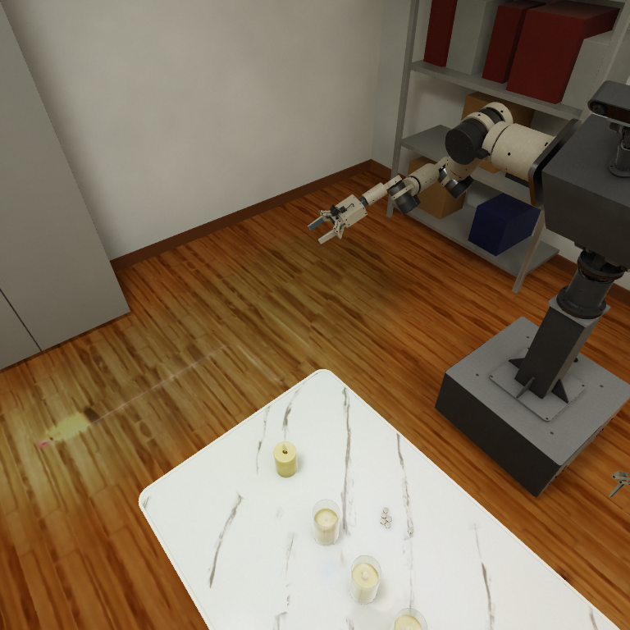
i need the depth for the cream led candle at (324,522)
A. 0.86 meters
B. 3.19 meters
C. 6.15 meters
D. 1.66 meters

A. 0.86 meters

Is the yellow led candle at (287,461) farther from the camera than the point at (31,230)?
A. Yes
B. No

B. No

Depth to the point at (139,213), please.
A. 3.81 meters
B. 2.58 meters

B. 2.58 meters

